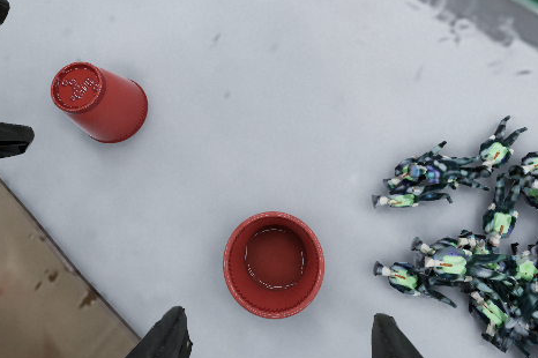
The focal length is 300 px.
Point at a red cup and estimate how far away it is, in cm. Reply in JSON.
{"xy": [258, 273], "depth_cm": 13.2}
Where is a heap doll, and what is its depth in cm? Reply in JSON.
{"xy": [432, 168], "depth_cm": 12.9}
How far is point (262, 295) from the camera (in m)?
0.124
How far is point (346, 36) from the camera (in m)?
0.168
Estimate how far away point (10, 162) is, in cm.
16.6
